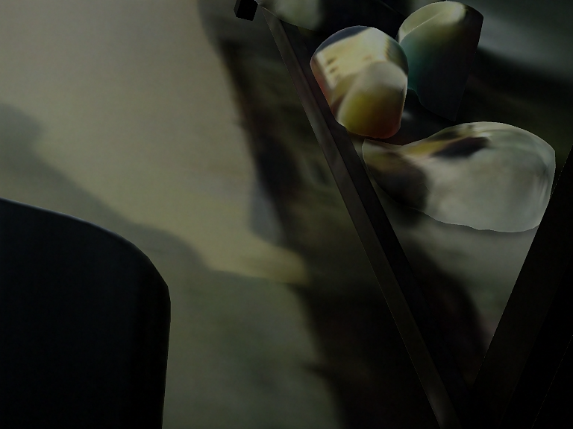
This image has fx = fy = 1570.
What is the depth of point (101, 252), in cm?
88.6
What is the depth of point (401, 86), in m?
1.66
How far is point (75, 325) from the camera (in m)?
0.81
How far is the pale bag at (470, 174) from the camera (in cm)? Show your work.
Actual size: about 18.5 cm
Edges: (366, 166), (552, 181)
Size in pixels = sqrt((552 - 366)^2 + (181 - 166)^2) = 187 px
Depth = focal length * actual size / size in pixels = 1570 * 18.5 / 187 = 155.3 cm
